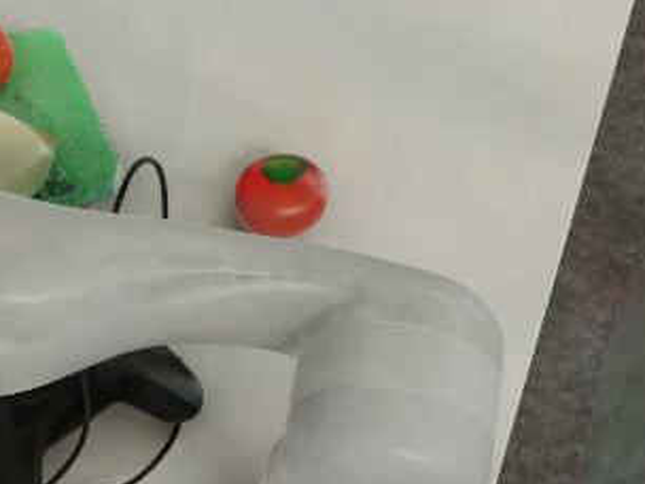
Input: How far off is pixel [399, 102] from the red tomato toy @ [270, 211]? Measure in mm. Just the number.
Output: 159
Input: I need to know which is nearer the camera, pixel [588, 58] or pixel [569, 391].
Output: pixel [588, 58]
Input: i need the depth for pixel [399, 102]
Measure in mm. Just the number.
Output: 1227
